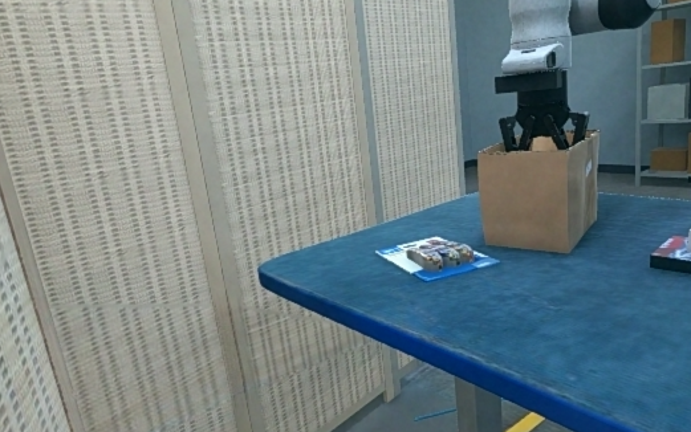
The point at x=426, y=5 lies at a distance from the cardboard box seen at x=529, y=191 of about 111.7 centimeters.
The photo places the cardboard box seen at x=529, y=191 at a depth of 74.4 centimeters.
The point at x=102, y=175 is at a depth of 101.4 centimeters.
